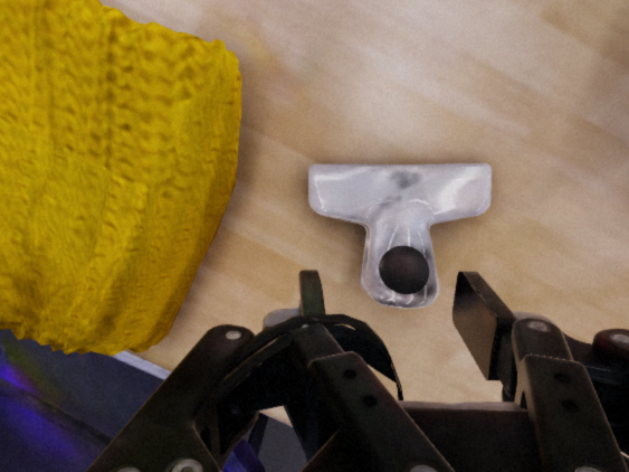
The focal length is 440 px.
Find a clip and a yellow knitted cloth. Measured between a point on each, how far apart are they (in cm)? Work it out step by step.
Clip: at (465, 190), depth ≈ 20.8 cm
Yellow knitted cloth: at (62, 226), depth ≈ 19.1 cm
Gap across the image ≈ 18.3 cm
Depth gap = 20.8 - 19.1 = 1.7 cm
Straight-line distance = √(gap across the image² + depth gap²) = √(18.3² + 1.7²) = 18.4 cm
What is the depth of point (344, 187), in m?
0.21
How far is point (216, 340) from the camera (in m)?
0.11
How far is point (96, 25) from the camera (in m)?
0.16
